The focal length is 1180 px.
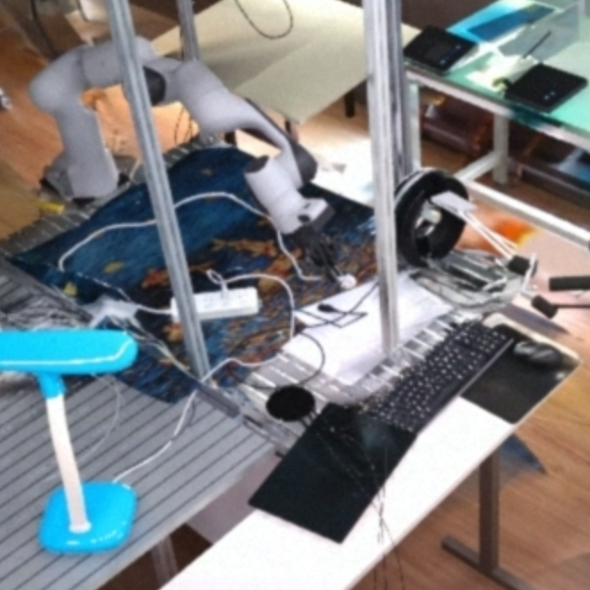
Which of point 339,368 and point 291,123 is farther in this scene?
point 291,123

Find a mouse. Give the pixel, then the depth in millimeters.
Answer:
(555,359), 2610 millimeters

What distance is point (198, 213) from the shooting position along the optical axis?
10.659 feet

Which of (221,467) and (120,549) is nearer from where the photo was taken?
(120,549)

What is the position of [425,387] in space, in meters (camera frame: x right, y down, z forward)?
(0.285, 0.203, 2.584)

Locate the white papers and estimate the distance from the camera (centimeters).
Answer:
[346,353], 270.8 centimeters

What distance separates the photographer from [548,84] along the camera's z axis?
3.600m

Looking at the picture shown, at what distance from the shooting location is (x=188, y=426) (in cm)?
246.6

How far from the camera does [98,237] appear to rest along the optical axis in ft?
10.496

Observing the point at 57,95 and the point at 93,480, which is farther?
the point at 57,95

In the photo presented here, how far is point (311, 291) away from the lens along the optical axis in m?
2.915

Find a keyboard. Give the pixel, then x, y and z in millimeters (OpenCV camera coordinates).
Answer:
[444,384], at (328, 195, 2584)

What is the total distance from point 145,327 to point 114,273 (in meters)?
0.253

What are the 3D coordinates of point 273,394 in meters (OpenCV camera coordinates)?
(-0.047, 0.221, 2.622)

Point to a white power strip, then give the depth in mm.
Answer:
(214, 311), 2850 mm

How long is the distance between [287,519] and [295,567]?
110 millimetres

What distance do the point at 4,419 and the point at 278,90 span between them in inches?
71.33

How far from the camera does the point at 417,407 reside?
2.536 meters

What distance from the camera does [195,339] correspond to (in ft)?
8.284

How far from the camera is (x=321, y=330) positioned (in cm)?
278.1

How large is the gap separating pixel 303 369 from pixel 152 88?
0.782 m
